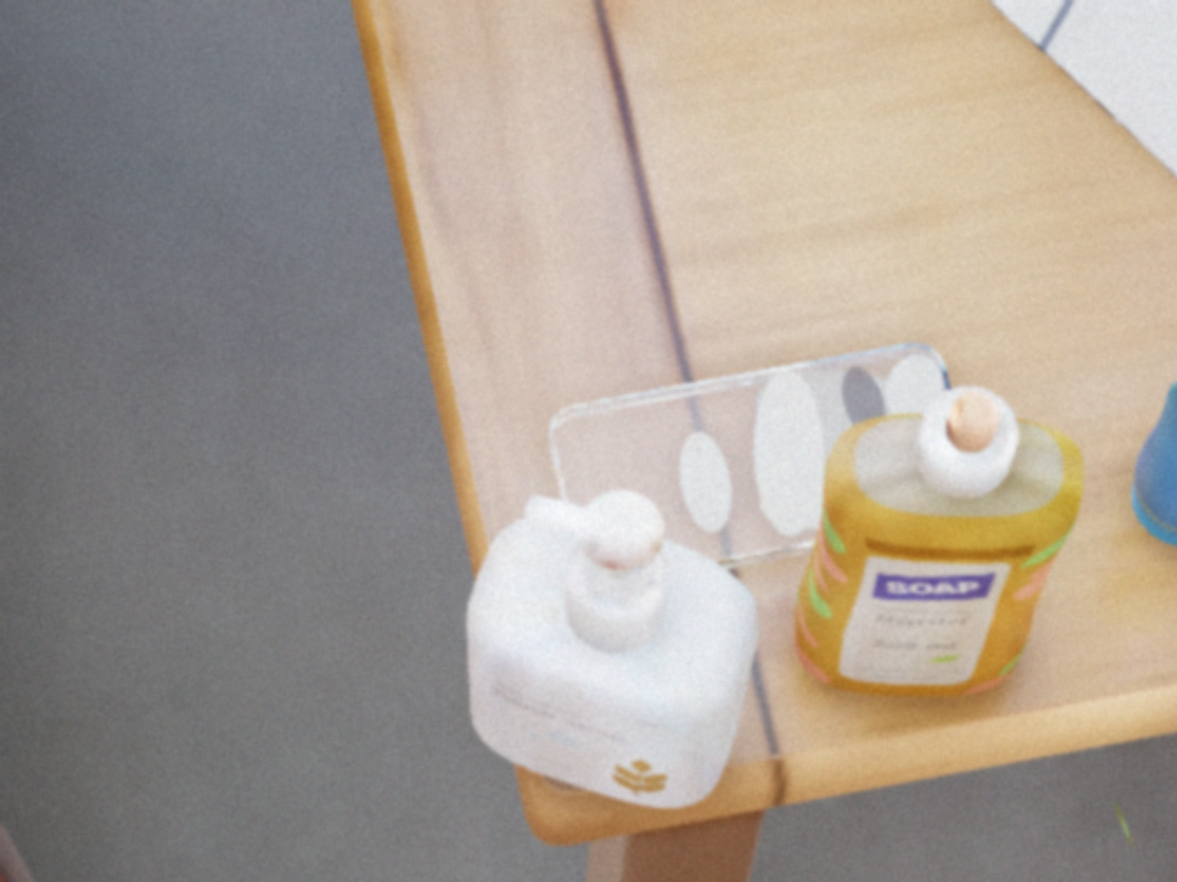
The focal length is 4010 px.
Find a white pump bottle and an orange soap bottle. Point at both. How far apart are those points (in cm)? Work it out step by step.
White pump bottle: at (643, 730), depth: about 130.8 cm
Orange soap bottle: at (876, 583), depth: about 131.4 cm
Difference across the image: about 9.0 cm
Depth difference = 131.4 - 130.8 = 0.6 cm
Total distance = sqrt(difference across the image^2 + depth difference^2) = sqrt(9.0^2 + 0.6^2) = 9.0 cm
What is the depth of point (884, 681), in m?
1.406
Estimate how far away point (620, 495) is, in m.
1.229
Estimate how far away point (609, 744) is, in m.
1.332
